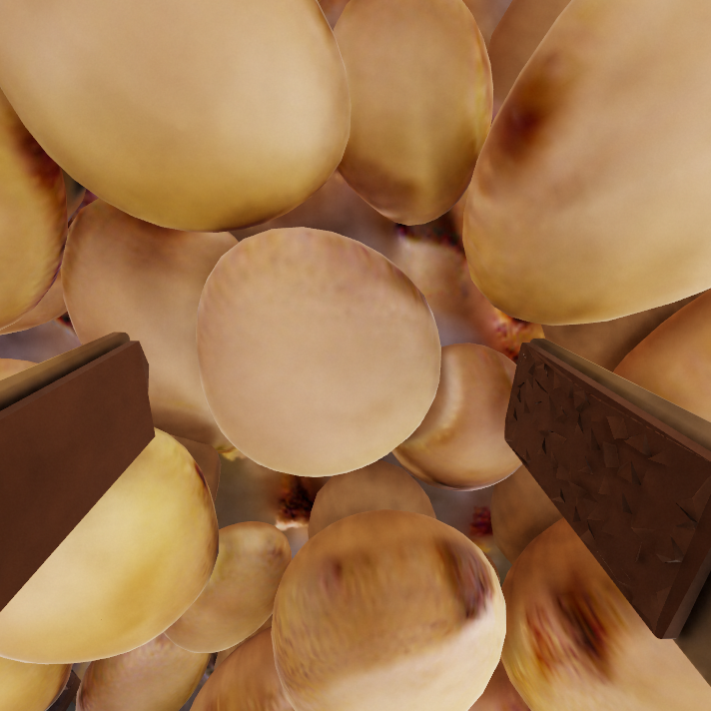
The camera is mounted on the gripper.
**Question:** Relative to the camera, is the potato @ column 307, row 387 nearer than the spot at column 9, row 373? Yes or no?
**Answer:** yes

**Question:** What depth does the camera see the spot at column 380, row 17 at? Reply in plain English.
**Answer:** I'd estimate 8.1 centimeters.

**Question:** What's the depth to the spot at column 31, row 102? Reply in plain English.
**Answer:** 6.4 centimeters or so.

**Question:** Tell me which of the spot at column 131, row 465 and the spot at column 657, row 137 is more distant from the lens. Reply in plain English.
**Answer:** That's the spot at column 131, row 465.

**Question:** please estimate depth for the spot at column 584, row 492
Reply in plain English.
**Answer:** The camera is 6.2 centimeters from the spot at column 584, row 492.

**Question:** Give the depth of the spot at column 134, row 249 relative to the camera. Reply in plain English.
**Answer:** It's 9.7 centimeters away.

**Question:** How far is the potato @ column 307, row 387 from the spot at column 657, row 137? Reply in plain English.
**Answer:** I get 6.6 centimeters.

